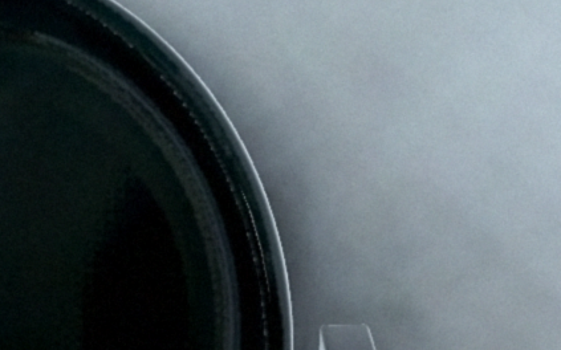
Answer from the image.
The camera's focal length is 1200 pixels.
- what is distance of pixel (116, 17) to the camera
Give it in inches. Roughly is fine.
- About 7 inches from the camera.
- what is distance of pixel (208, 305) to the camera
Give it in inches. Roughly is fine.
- About 8 inches from the camera.
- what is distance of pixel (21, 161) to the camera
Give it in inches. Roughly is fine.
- About 9 inches from the camera.
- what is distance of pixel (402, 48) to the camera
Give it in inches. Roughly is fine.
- About 8 inches from the camera.
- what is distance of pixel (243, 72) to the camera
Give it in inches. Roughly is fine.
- About 8 inches from the camera.
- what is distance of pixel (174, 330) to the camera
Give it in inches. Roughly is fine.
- About 7 inches from the camera.
